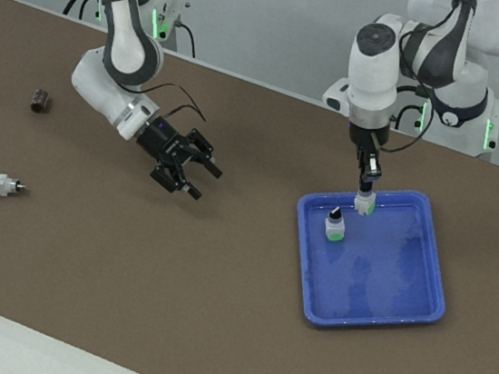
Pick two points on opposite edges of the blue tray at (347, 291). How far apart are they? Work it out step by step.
Physical size ≈ 26.3 cm
Edge pixels: (300, 260), (437, 255)
Size in pixels = sqrt((437 - 300)^2 + (260 - 255)^2) = 137 px
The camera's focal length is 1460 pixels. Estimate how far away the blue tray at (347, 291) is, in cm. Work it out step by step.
Depth = focal length * physical size / size in pixels = 1460 * 26.3 / 137 = 280.3 cm
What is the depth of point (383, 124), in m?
2.59
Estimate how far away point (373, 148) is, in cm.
263.6
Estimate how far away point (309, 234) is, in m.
2.87
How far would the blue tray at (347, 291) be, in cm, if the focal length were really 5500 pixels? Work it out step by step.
Depth = focal length * physical size / size in pixels = 5500 * 26.3 / 137 = 1055.8 cm
